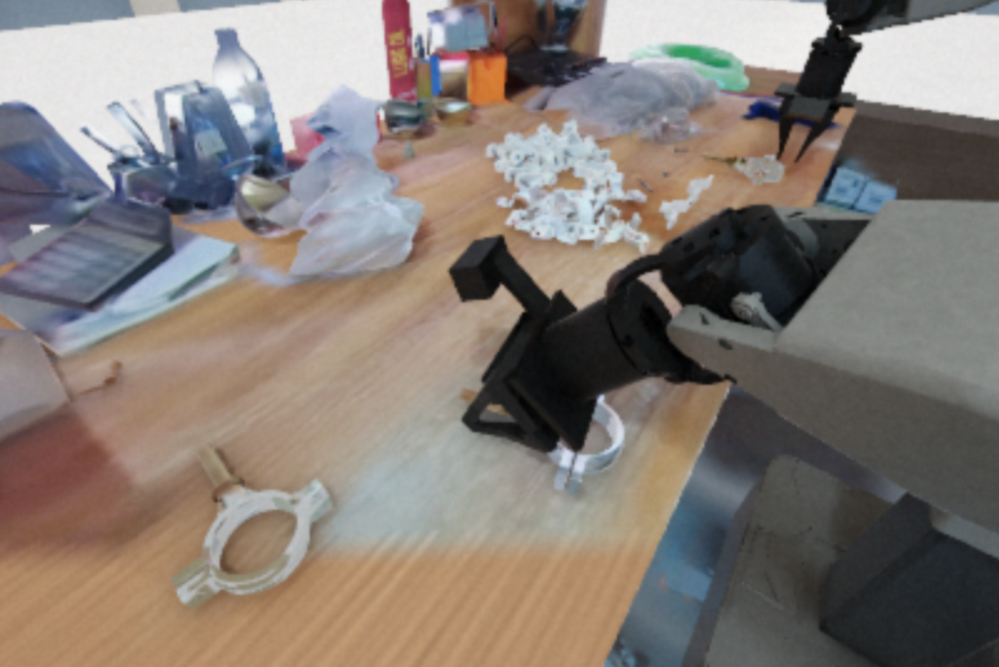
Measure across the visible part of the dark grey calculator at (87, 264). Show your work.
True span: about 16.6 cm
Edges: (37, 302), (167, 207)
Apparent span = sqrt((167 - 37)^2 + (302 - 207)^2) = 161 px
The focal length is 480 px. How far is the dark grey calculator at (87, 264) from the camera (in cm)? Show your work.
Distance = focal length * true span / apparent span = 480 * 16.6 / 161 = 49.5 cm
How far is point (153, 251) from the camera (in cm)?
52.0
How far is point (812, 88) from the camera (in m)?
0.672
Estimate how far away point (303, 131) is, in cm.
80.3
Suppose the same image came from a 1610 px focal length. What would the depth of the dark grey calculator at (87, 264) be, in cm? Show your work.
Distance = focal length * true span / apparent span = 1610 * 16.6 / 161 = 166.0 cm
